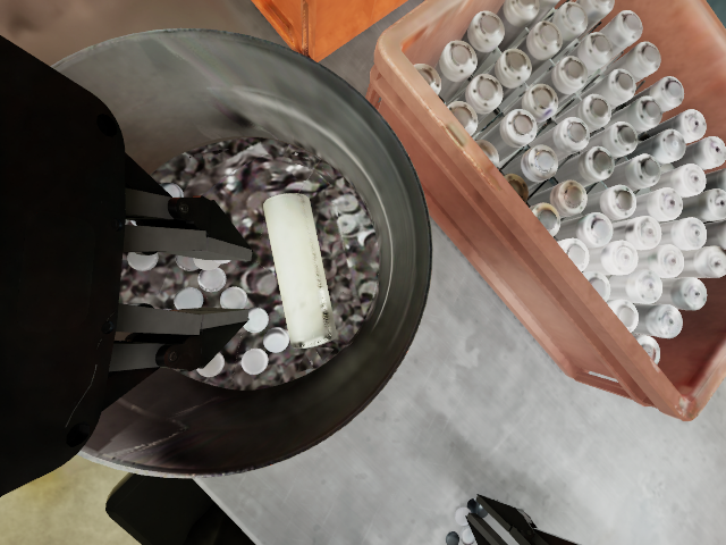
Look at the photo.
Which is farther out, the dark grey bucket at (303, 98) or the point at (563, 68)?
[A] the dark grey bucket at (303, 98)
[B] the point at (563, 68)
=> [B]
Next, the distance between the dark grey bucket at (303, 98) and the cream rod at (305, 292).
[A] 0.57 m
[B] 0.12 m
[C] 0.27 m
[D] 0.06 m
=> [B]
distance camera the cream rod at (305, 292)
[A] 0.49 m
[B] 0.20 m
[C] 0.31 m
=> [B]
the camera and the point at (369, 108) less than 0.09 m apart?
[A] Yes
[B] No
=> [B]
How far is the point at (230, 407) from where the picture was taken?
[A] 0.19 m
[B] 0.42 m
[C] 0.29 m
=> [A]
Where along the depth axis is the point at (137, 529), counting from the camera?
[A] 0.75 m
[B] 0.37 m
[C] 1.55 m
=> [A]
